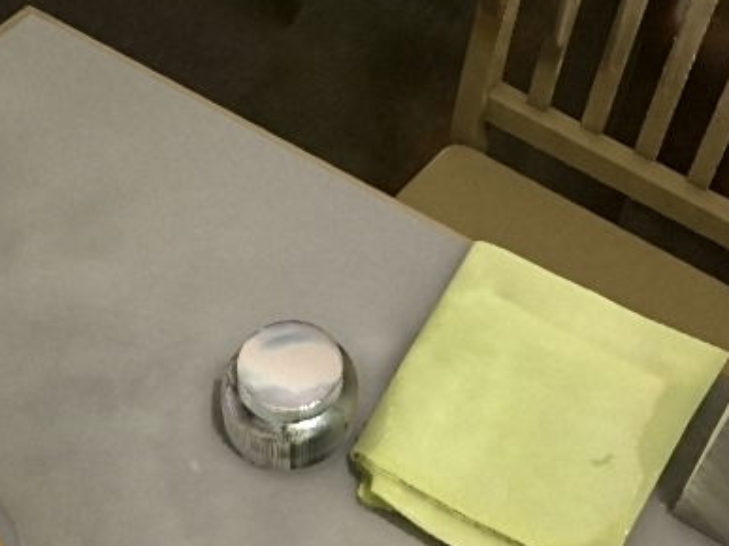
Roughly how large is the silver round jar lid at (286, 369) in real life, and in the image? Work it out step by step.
Actual size ≈ 6.0 cm
Edge pixels: (237, 369), (342, 369)
Apparent size = 342 − 237 = 105 px
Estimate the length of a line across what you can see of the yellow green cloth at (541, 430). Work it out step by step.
Actual size ≈ 17.1 cm
Edge pixels: (405, 358), (652, 489)
Apparent size = √((652 − 405)² + (489 − 358)²) = 280 px
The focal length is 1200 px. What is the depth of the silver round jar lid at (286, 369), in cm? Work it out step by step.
Depth = focal length × actual size / apparent size = 1200 × 6.0 / 105 = 68.6 cm
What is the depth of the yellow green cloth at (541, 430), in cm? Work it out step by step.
Depth = focal length × actual size / apparent size = 1200 × 17.1 / 280 = 73.3 cm
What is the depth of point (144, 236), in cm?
80.9
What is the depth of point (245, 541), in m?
0.692
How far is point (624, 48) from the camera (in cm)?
116.7
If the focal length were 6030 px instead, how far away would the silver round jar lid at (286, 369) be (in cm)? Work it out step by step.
Depth = focal length × actual size / apparent size = 6030 × 6.0 / 105 = 344.6 cm
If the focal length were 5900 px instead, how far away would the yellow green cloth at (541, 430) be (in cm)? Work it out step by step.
Depth = focal length × actual size / apparent size = 5900 × 17.1 / 280 = 360.3 cm
